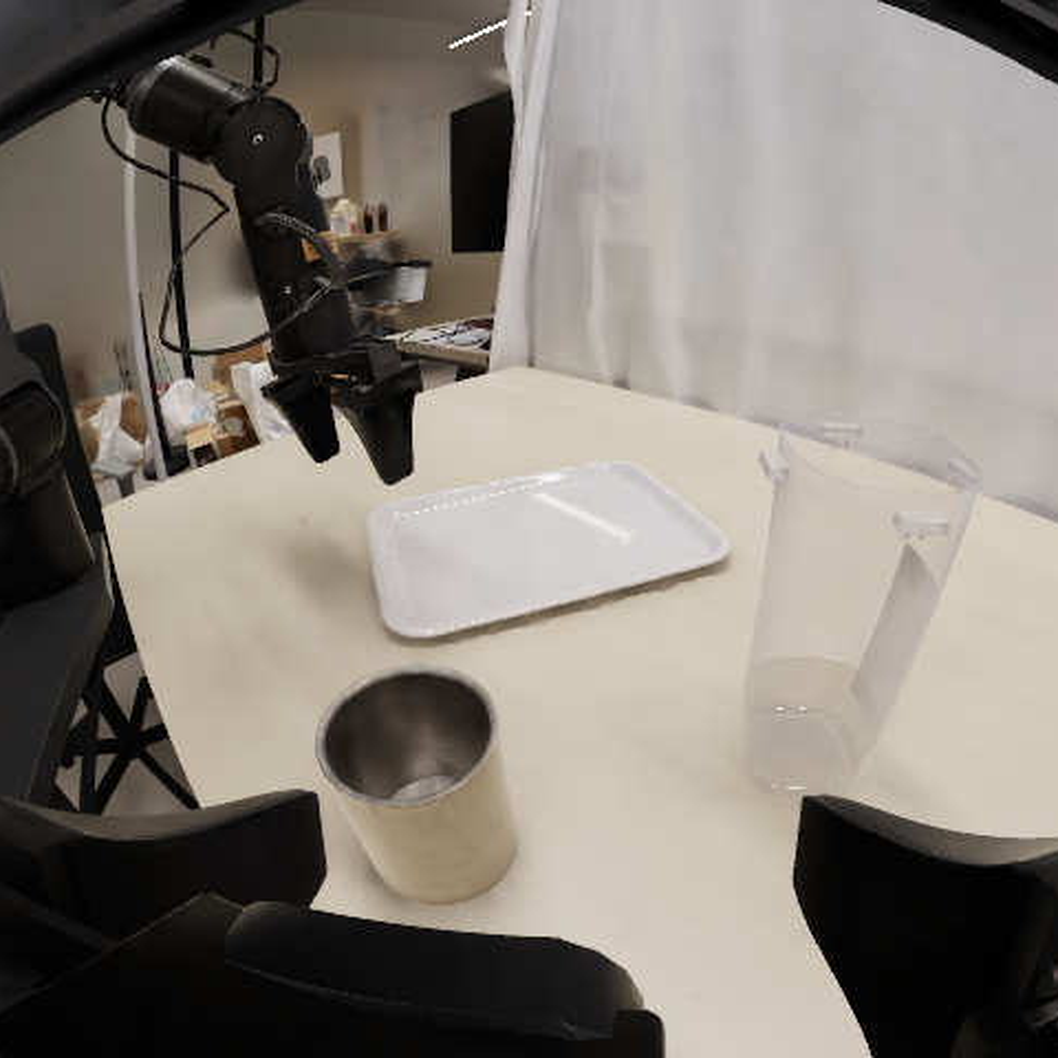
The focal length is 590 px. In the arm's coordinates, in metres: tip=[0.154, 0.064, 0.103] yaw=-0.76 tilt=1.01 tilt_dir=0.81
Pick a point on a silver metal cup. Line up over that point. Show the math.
Silver metal cup: at (430, 840)
Spot straight below the gripper: (573, 1009)
Gap right in the image ≈ -0.049 m
Gap up in the image ≈ 0.046 m
Image right, in the arm's axes = (cos(yaw), sin(yaw)) = (cos(-0.76), sin(-0.76)) = (0.725, -0.689)
Image up, in the arm's axes = (-sin(yaw), cos(yaw)) = (0.689, 0.725)
Move = gap right × image right + gap up × image up = -0.049 × (0.725, -0.689) + 0.046 × (0.689, 0.725) = (-0.004, 0.067) m
New position = tip + move = (0.154, 0.064) + (-0.004, 0.067) = (0.150, 0.131) m
Length of the move = √((-0.004)² + 0.067²) = 0.067 m
Lined up already (within 0.02 m)? 0.067 ≥ 0.02, so no
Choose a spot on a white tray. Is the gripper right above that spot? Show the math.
White tray: at (521, 556)
Spot straight below the gripper: (573, 1009)
Gap right in the image ≈ -0.046 m
Gap up in the image ≈ 0.319 m
Image right, in the arm's axes = (cos(yaw), sin(yaw)) = (cos(-0.76), sin(-0.76)) = (0.725, -0.689)
Image up, in the arm's axes = (-sin(yaw), cos(yaw)) = (0.689, 0.725)
Move = gap right × image right + gap up × image up = -0.046 × (0.725, -0.689) + 0.319 × (0.689, 0.725) = (0.186, 0.263) m
New position = tip + move = (0.154, 0.064) + (0.186, 0.263) = (0.340, 0.327) m
Length of the move = √(0.186² + 0.263²) = 0.322 m
Lined up (within 0.02 m)? 0.322 ≥ 0.02, so no
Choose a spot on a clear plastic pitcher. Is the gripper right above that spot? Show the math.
Clear plastic pitcher: at (849, 516)
Spot straight below the gripper: (573, 1009)
Gap right in the image ≈ 0.089 m
Gap up in the image ≈ 0.095 m
Image right, in the arm's axes = (cos(yaw), sin(yaw)) = (cos(-0.76), sin(-0.76)) = (0.725, -0.689)
Image up, in the arm's axes = (-sin(yaw), cos(yaw)) = (0.689, 0.725)
Move = gap right × image right + gap up × image up = 0.089 × (0.725, -0.689) + 0.095 × (0.689, 0.725) = (0.130, 0.008) m
New position = tip + move = (0.154, 0.064) + (0.130, 0.008) = (0.284, 0.072) m
Length of the move = √(0.130² + 0.008²) = 0.130 m
Lined up (within 0.02 m)? 0.130 ≥ 0.02, so no
